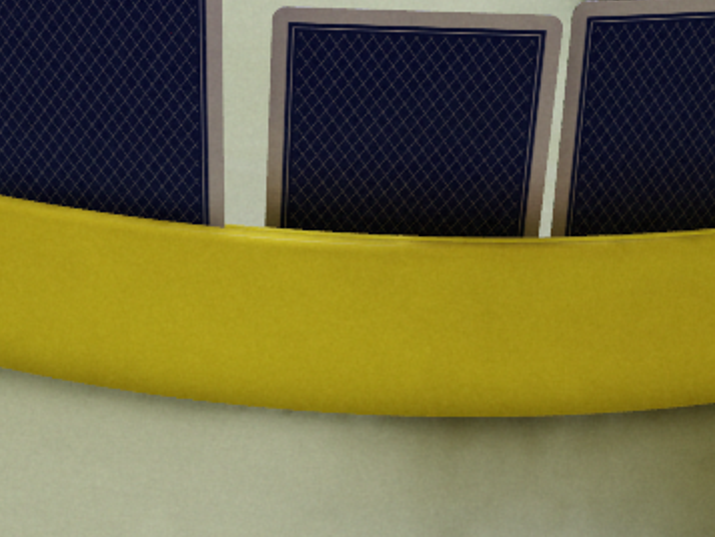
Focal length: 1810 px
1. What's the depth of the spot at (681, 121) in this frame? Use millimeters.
425 millimetres
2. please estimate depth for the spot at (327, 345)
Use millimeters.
416 millimetres
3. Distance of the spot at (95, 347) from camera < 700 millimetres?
yes
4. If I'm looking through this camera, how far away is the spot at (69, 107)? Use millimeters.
402 millimetres
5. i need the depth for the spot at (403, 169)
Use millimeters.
416 millimetres
